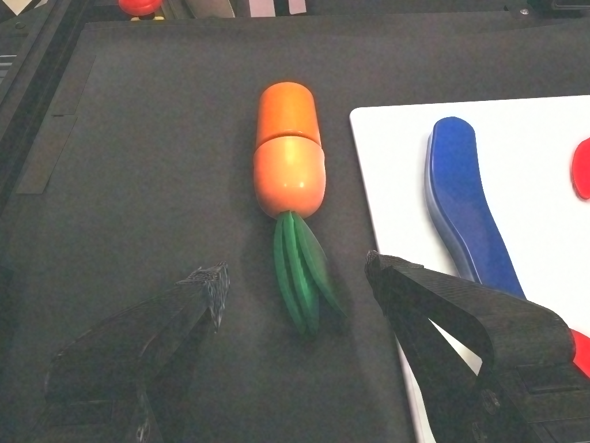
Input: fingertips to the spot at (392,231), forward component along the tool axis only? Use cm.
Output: 2.7 cm.
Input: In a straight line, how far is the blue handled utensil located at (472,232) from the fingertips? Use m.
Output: 0.089 m.
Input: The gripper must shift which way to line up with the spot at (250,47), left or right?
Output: Left.
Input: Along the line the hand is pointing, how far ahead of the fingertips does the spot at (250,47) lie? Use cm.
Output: 17.7 cm.
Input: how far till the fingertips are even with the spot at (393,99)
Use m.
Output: 0.118 m.
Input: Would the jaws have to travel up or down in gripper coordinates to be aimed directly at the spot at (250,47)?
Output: Up.
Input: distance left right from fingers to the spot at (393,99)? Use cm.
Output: Right by 7.9 cm.
